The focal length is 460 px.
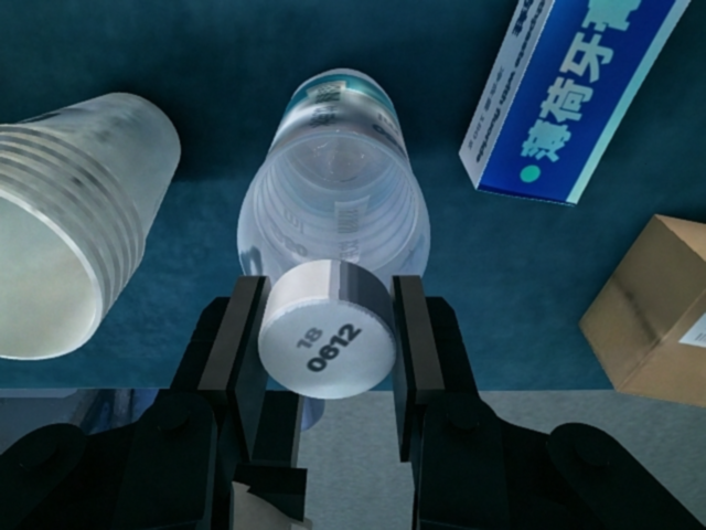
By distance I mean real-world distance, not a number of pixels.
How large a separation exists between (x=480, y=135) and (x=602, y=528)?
7.42 inches

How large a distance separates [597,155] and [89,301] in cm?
22.2

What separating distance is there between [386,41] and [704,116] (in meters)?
0.167

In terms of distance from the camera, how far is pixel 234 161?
0.252 metres

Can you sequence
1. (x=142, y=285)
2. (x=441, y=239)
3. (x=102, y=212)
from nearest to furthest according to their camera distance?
(x=102, y=212)
(x=441, y=239)
(x=142, y=285)

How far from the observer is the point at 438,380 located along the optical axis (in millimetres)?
83

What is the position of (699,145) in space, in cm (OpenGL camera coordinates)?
(18.4, 6.3, -24.5)

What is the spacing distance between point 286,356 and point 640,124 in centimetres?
23.3

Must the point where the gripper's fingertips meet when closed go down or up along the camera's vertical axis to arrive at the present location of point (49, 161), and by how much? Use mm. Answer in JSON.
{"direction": "up", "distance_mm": 47}

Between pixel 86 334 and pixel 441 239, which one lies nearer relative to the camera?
pixel 86 334

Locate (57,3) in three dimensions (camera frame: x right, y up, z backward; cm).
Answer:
(-13.4, 11.8, -20.9)

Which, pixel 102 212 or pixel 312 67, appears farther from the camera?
pixel 312 67

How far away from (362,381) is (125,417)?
528 mm

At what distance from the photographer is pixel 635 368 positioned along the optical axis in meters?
0.256

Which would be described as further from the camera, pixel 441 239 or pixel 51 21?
pixel 441 239

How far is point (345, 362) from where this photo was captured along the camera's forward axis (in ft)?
0.333

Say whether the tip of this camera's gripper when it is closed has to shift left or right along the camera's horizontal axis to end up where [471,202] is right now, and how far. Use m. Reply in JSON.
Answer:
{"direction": "right", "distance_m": 0.073}

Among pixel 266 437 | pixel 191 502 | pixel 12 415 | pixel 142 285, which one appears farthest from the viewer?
pixel 12 415

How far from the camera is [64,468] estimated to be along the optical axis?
6.8 centimetres

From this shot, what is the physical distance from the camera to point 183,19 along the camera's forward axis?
0.213 meters

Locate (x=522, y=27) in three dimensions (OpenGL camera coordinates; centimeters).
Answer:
(7.2, 10.1, -19.7)

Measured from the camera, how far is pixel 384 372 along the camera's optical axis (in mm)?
103

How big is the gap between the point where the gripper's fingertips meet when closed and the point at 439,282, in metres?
0.195

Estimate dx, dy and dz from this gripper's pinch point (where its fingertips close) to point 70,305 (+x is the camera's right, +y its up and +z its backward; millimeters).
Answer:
(-106, -2, -71)

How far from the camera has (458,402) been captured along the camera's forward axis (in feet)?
0.254

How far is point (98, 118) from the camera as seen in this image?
0.620 feet

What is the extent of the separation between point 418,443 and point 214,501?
3.7 centimetres
